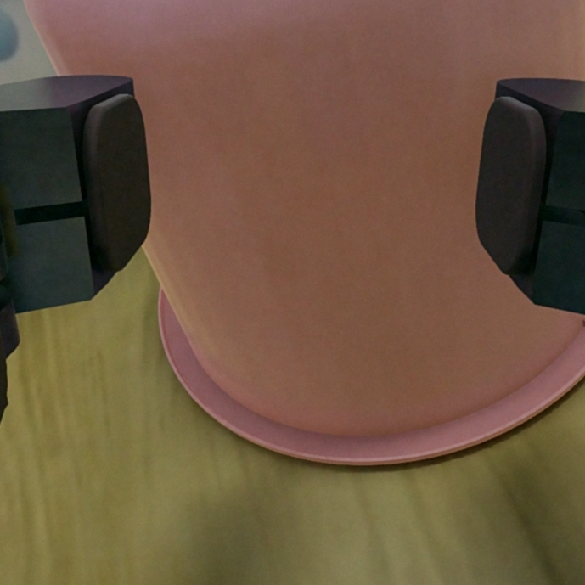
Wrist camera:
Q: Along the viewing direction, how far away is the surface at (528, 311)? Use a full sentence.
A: From the viewpoint of this photo, the surface at (528, 311) is 21.5 centimetres away.
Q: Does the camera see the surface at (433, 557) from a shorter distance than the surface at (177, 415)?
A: Yes
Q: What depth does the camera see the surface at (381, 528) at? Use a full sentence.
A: In camera coordinates, the surface at (381, 528) has a depth of 22.5 centimetres.
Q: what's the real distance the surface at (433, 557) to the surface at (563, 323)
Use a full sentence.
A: distance from the surface at (433, 557) to the surface at (563, 323) is roughly 9.1 centimetres
